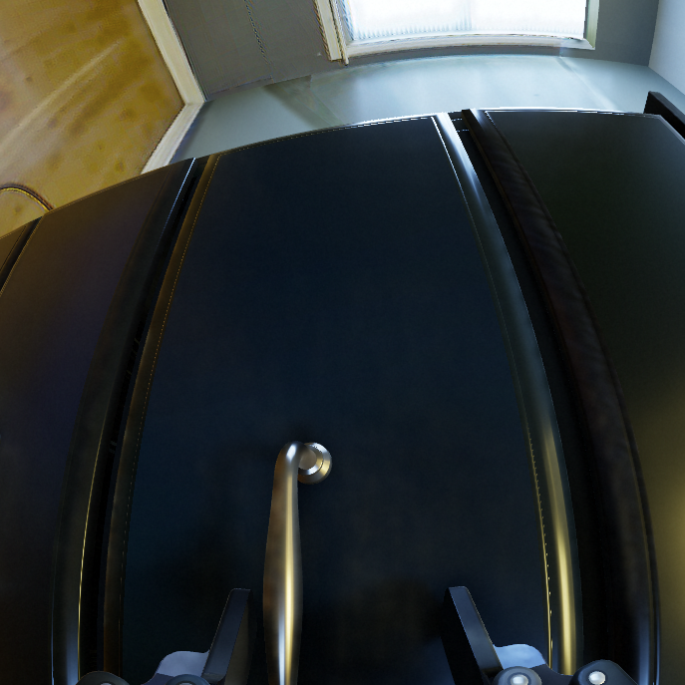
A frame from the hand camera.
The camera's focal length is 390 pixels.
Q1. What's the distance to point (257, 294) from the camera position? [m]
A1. Approx. 0.193 m.

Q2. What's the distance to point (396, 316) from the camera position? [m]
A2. Approx. 0.172 m.

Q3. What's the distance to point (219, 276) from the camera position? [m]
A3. Approx. 0.206 m.

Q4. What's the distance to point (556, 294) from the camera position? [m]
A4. Approx. 0.163 m.

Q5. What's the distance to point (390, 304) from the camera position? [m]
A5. Approx. 0.175 m.

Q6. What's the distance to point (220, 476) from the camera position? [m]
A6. Approx. 0.149 m.

